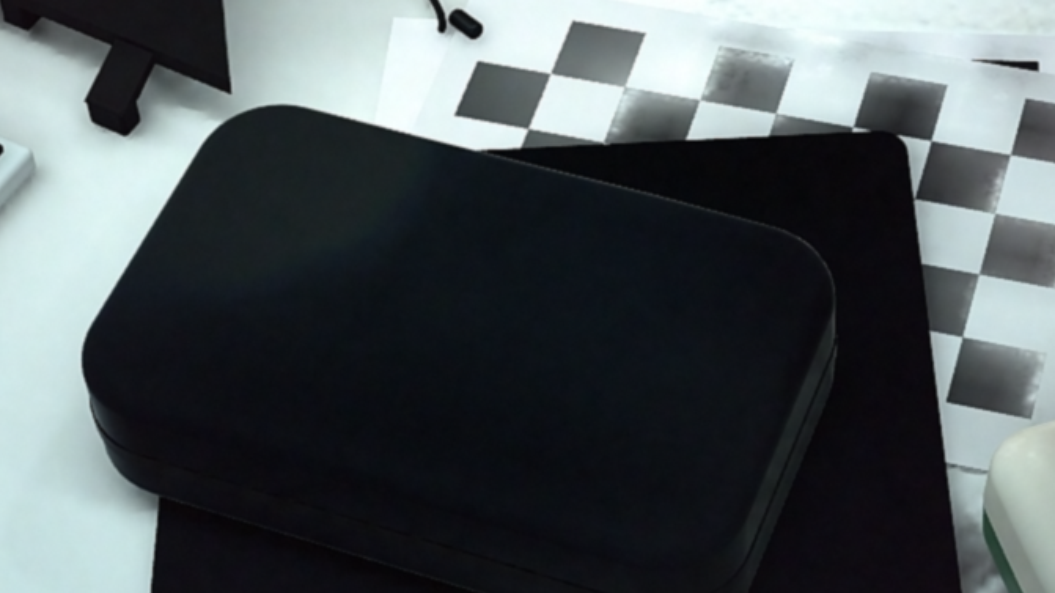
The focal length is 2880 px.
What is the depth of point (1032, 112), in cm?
120.6
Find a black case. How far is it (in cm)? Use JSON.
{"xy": [411, 416], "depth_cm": 104.3}
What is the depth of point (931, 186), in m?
1.183
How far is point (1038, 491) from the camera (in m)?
1.013
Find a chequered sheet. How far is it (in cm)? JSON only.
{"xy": [997, 49], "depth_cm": 123.3}
